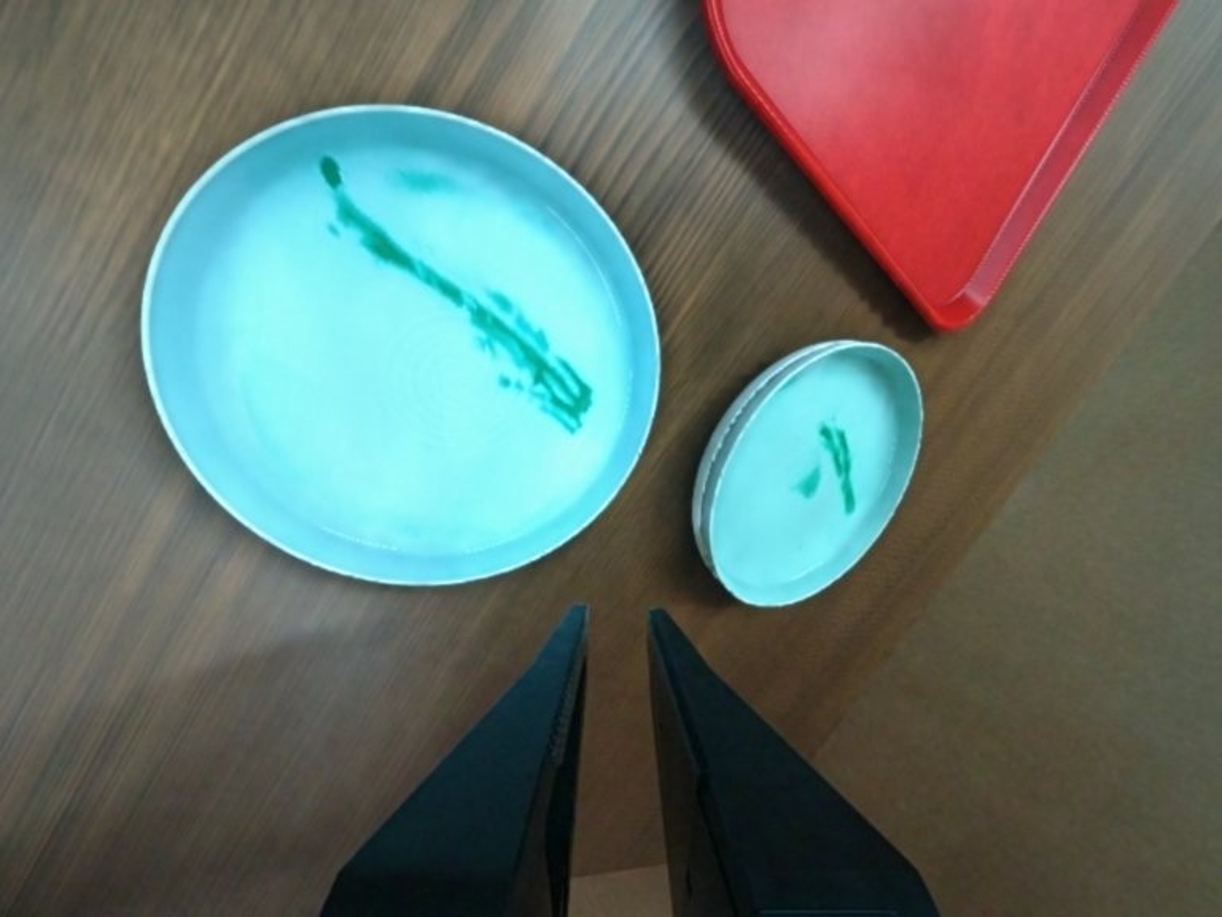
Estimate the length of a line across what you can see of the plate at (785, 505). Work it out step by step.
Physical size ~ 18.6 cm
Edge pixels: (734, 595), (887, 348)
Apparent size = sqrt((887 - 734)**2 + (595 - 348)**2) = 291 px
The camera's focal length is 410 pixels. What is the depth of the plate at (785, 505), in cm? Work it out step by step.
Depth = focal length * physical size / apparent size = 410 * 18.6 / 291 = 26.2 cm
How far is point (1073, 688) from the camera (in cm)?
38.1
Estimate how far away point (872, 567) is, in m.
0.402
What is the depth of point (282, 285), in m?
0.147
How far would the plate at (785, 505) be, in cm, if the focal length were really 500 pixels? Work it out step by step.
Depth = focal length * physical size / apparent size = 500 * 18.6 / 291 = 32.0 cm
